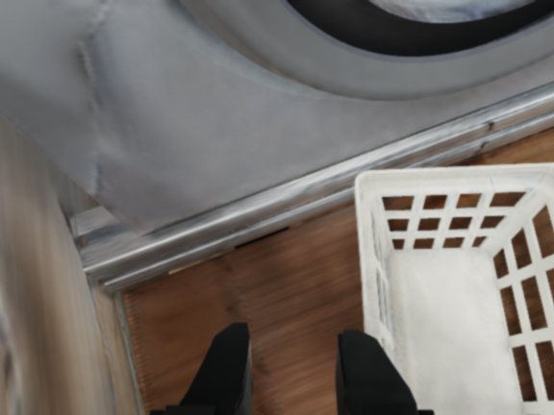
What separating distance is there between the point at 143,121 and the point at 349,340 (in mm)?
108

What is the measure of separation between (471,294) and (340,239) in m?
0.080

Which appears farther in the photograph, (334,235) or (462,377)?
(334,235)

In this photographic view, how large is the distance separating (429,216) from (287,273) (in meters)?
0.089

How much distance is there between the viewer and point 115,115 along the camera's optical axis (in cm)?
15.6

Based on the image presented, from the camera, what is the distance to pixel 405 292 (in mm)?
241

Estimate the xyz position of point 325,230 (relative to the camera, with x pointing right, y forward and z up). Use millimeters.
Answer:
(30, 265, -14)

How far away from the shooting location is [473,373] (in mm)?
219

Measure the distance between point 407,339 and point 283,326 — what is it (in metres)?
0.069

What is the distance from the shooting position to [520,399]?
0.210 metres

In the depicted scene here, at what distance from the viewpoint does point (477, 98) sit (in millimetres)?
233

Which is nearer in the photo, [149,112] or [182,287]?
[149,112]

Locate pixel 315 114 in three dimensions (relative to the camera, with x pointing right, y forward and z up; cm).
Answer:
(1.8, 19.6, 4.3)

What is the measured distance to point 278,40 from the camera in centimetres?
12.2

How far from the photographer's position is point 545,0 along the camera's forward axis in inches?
6.77

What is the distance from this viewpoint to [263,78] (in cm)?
16.5

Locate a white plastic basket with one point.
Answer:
(462, 376)

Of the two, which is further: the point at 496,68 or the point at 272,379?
the point at 272,379
